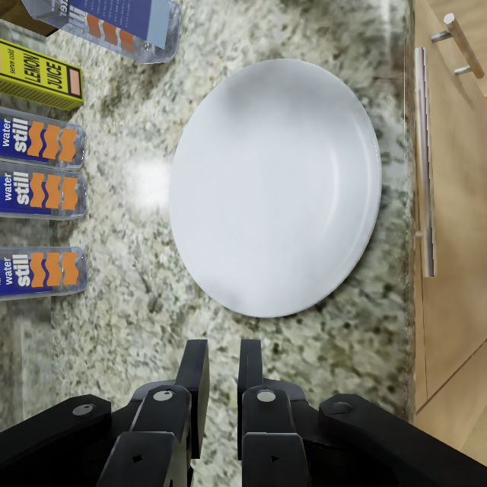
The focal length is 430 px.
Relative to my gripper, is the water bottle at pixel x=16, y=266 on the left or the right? left
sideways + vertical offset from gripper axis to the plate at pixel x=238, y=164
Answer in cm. right: 0.2 cm; up: 7.4 cm
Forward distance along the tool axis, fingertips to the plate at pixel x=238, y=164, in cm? approximately 26.1 cm
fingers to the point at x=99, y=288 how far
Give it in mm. approximately 429 mm
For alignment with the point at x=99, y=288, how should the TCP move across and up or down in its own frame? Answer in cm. left: 17.7 cm; down: 7.9 cm
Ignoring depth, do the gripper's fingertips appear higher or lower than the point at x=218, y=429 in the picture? higher
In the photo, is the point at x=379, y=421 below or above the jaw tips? below
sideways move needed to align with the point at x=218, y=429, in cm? left: 1.8 cm
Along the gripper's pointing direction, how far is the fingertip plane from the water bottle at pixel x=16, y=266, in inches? approximately 13.0 in
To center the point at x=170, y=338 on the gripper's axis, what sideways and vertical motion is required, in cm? left: 7.2 cm; down: 11.0 cm
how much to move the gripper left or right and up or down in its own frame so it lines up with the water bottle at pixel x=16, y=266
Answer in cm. left: 25.1 cm; down: 3.9 cm
